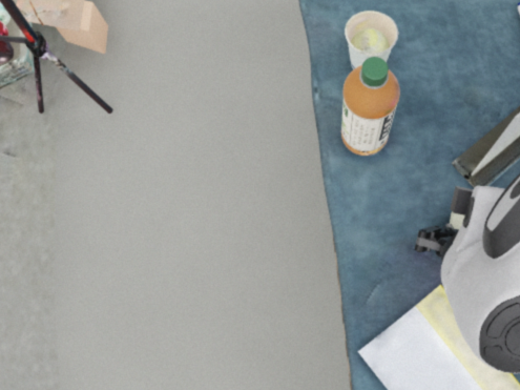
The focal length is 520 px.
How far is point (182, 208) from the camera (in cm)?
148.1
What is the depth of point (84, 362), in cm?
131.4
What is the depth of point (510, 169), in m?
0.705
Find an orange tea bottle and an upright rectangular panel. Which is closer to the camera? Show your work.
Orange tea bottle: at (362, 111), depth ≈ 59.1 cm
Upright rectangular panel: at (494, 159), depth ≈ 71.0 cm
Depths: 59.1 < 71.0
Answer: orange tea bottle
